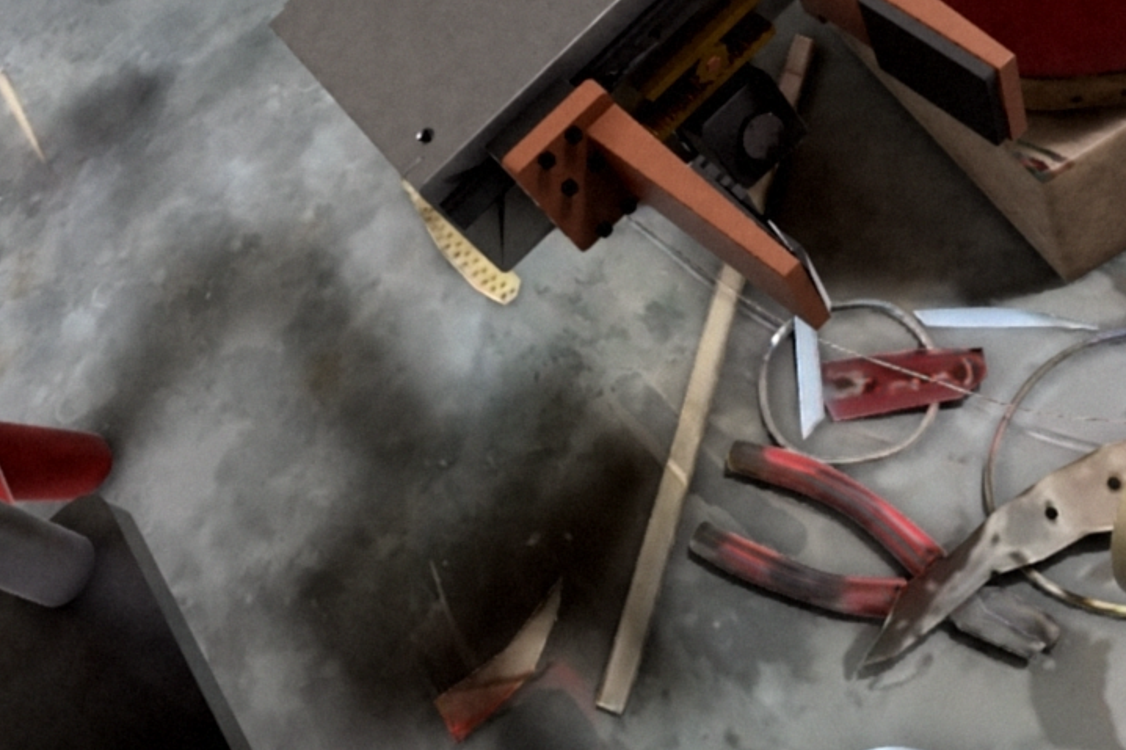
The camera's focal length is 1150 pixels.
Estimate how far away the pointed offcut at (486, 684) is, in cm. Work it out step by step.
Actual size ≈ 7.4 cm
Edges: (447, 723), (558, 615)
Size in the image = √((558 - 447)² + (723 - 615)²) = 155 px
Depth = focal length × actual size / size in the image = 1150 × 7.4 / 155 = 54.9 cm
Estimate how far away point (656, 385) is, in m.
0.620
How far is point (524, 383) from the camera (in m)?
0.650
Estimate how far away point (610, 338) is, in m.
0.645
